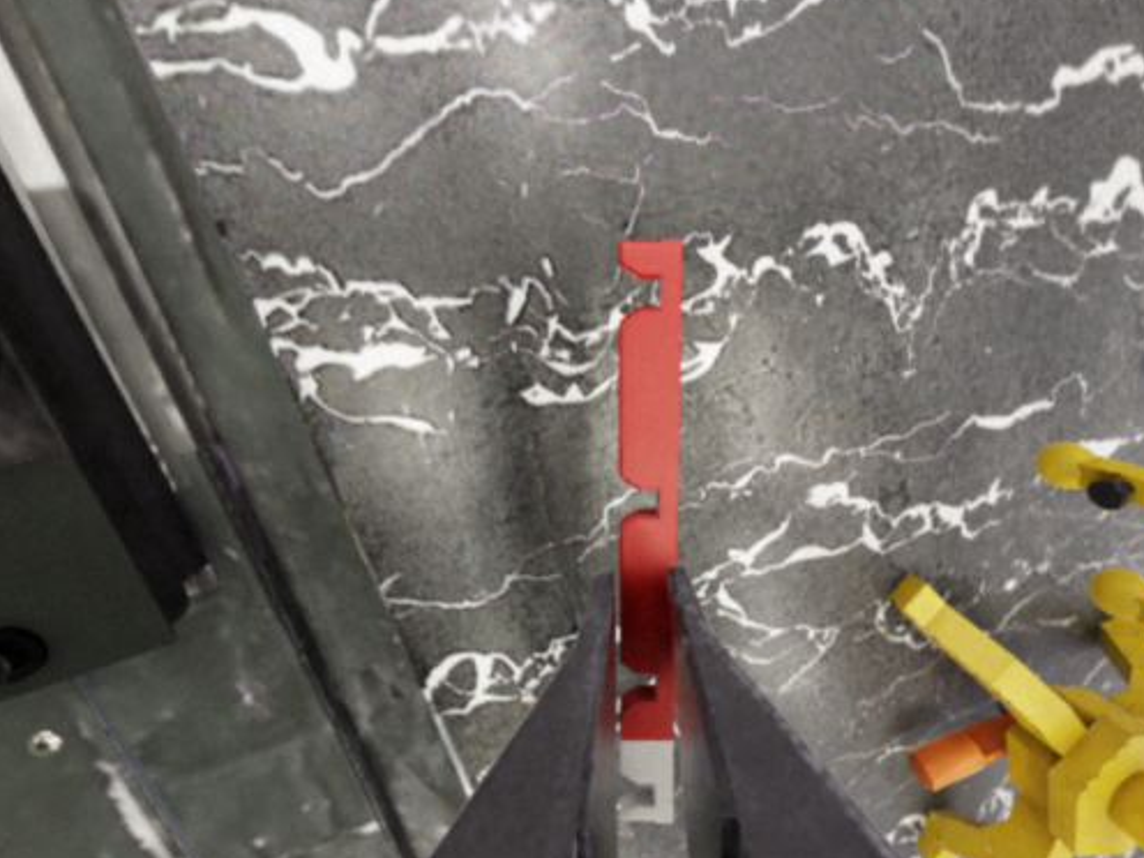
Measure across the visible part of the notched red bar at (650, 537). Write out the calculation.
True size ≈ 15.8 cm
Endpoints: (650, 240), (650, 821)
Size in pixels = 821 - 240 = 581 px
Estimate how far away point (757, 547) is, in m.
0.200
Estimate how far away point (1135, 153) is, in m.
0.209
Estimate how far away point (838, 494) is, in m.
0.205
